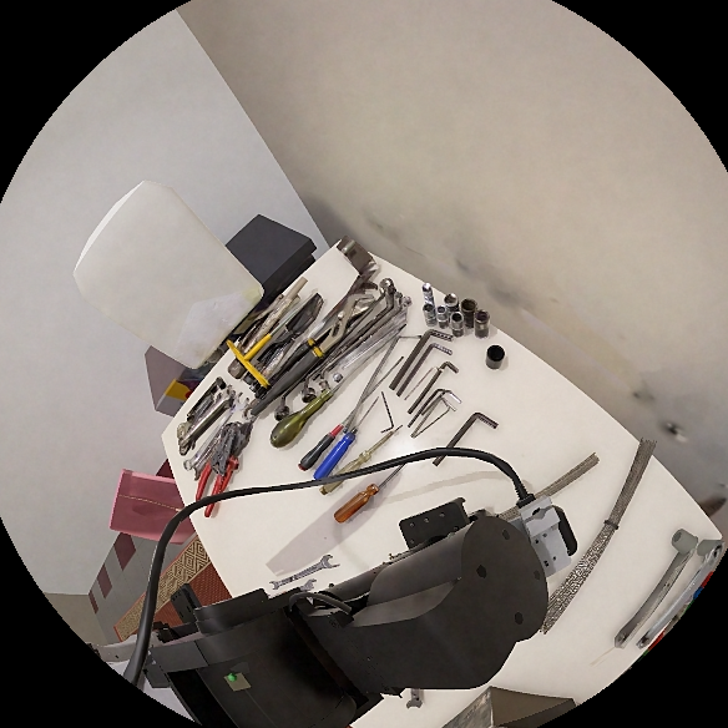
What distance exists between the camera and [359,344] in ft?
1.33

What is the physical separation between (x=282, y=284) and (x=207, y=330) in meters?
0.24

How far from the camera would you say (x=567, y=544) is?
12.3 cm

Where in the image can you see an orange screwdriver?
(367,494)

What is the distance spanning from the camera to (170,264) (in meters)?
0.33

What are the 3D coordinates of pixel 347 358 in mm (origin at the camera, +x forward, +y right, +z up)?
(400, -24, 8)

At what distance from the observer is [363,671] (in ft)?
0.21

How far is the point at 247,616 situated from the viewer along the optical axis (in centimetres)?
7.9

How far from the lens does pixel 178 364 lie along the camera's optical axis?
57.4cm

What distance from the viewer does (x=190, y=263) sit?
34.9 cm

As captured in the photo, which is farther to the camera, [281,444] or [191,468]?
[191,468]

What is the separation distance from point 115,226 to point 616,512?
0.73 m

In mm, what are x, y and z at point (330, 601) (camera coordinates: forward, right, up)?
(83, -14, -96)

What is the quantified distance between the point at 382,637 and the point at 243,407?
432 millimetres

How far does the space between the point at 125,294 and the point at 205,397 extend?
0.821 ft

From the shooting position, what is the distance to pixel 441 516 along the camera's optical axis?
0.601 feet

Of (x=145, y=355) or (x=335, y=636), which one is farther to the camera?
(x=145, y=355)

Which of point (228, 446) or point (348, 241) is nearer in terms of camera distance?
point (228, 446)
